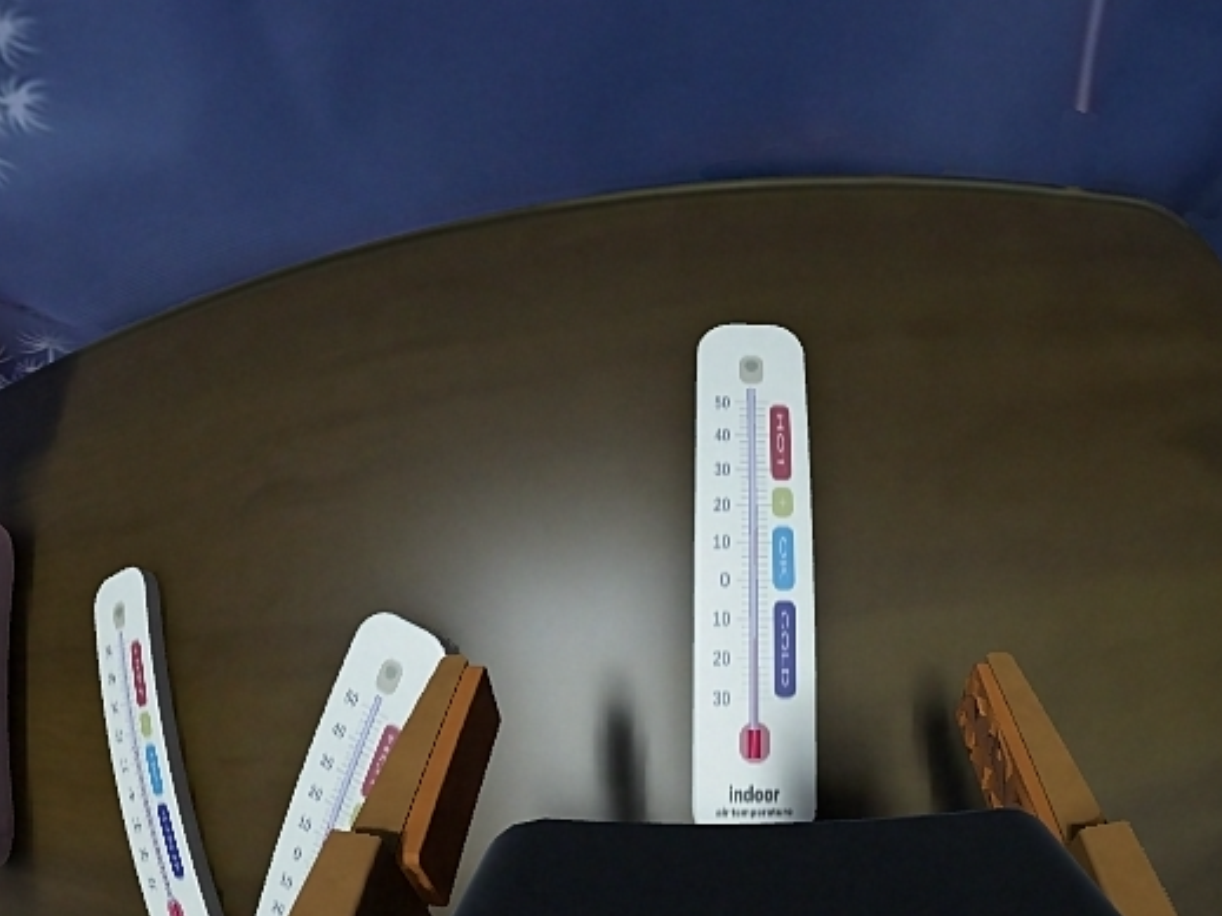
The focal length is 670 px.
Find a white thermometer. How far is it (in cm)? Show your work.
Pixel: (764, 596)
Edges: (695, 574), (814, 574)
Size in the image = 814 - 695 = 119 px
Physical size: about 3.0 cm
Distance from the camera = focal length * physical size / size in the image = 670 * 3.0 / 119 = 16.9 cm
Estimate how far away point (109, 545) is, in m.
0.181
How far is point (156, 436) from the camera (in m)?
0.191
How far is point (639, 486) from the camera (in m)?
0.185
